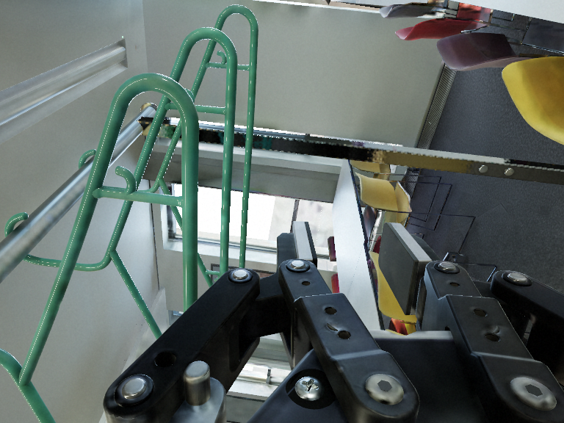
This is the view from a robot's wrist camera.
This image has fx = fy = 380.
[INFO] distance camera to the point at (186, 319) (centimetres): 9.6
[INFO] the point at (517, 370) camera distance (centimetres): 7.4
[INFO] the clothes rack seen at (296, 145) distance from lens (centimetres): 62.6
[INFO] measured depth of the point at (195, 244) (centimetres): 20.9
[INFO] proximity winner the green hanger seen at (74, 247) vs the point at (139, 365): point at (139, 365)
